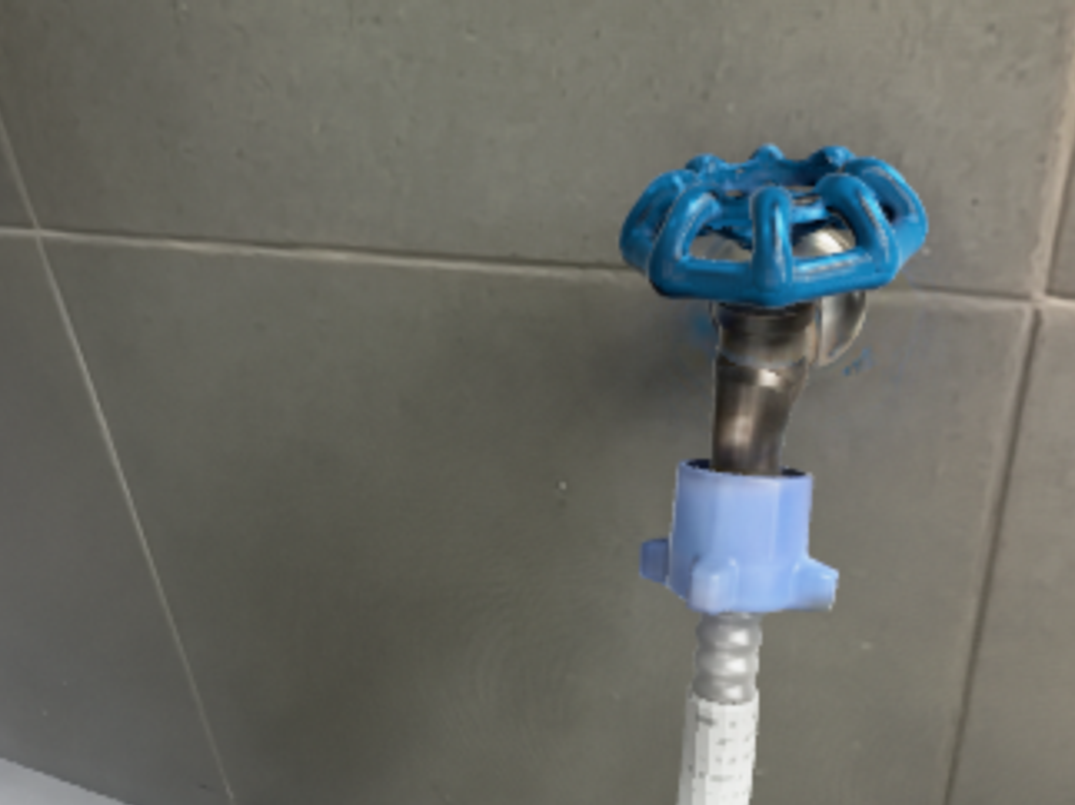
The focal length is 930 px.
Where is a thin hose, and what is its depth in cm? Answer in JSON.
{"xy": [707, 753], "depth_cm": 21.4}
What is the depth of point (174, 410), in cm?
37.1
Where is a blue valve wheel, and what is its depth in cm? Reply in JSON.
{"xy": [700, 207], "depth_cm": 17.3}
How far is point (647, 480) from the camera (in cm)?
29.8
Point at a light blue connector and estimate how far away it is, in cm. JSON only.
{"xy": [743, 523], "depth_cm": 19.7}
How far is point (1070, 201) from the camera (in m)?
0.216
